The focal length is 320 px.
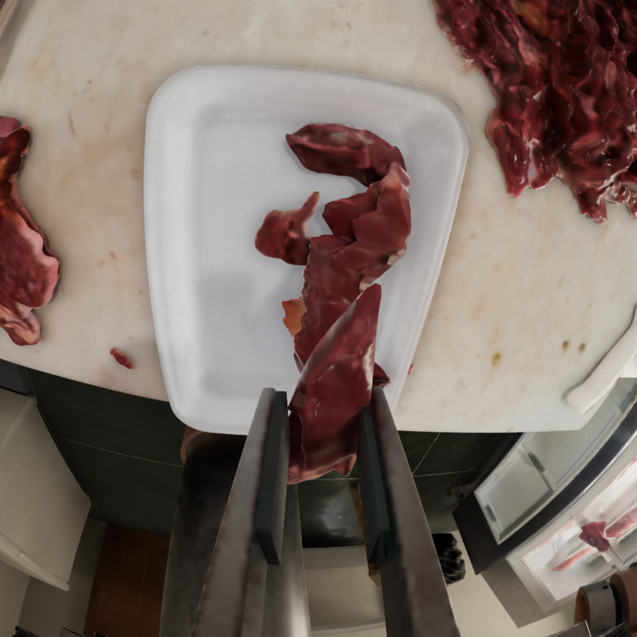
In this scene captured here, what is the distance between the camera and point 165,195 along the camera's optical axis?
0.125 m

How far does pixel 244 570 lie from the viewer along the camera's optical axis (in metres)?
0.041

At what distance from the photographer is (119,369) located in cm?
19.2

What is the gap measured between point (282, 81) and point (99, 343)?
0.627 feet

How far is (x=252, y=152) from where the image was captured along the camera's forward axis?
13.6 centimetres

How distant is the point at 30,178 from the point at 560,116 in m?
0.306

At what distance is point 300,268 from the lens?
0.168 m

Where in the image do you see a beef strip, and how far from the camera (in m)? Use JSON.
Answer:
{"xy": [328, 435], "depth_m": 0.081}

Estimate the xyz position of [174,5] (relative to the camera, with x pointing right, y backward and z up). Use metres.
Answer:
(-0.072, -0.092, 0.156)

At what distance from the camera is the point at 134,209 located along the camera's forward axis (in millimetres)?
144

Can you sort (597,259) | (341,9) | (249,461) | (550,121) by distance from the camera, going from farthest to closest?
1. (597,259)
2. (550,121)
3. (341,9)
4. (249,461)

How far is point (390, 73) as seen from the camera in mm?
122

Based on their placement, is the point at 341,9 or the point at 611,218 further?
the point at 611,218

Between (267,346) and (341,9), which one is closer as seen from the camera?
(341,9)

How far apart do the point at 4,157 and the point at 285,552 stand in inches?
15.42

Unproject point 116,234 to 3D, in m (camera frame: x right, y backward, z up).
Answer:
(-0.113, -0.149, 0.047)

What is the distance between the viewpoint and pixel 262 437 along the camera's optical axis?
7.0 centimetres

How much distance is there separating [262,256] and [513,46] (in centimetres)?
17.4
